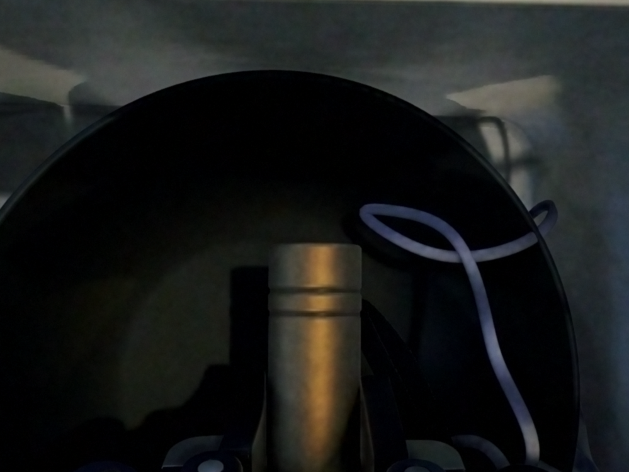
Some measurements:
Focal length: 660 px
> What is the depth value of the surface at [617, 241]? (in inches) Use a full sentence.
The surface at [617, 241] lies at roughly 7.8 inches from the camera.
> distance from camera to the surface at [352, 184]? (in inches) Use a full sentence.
In camera coordinates, the surface at [352, 184] has a depth of 8.8 inches.
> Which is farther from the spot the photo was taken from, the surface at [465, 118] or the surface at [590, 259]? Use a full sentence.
Of the surface at [465, 118] and the surface at [590, 259], the one farther from the camera is the surface at [465, 118].
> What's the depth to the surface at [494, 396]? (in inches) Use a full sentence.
The camera is separated from the surface at [494, 396] by 8.5 inches.
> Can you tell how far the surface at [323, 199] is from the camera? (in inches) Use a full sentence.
The distance between the lens and the surface at [323, 199] is 9.0 inches.
